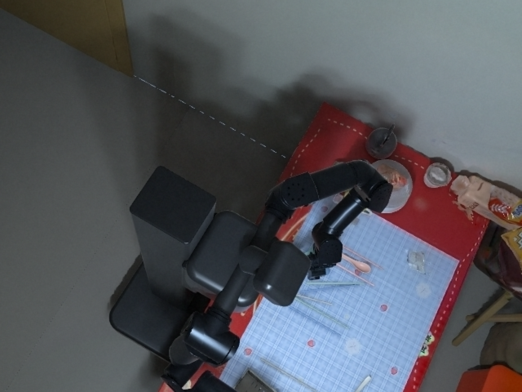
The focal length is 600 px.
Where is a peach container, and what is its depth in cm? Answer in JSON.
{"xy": [473, 187], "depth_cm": 237.5}
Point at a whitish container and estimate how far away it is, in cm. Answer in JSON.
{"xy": [440, 171], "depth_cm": 241.9}
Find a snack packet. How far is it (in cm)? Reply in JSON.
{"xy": [502, 210], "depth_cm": 232.1}
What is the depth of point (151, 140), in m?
3.152
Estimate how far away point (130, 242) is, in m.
2.972
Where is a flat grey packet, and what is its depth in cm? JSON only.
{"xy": [413, 256], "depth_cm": 233.8}
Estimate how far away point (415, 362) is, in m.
2.213
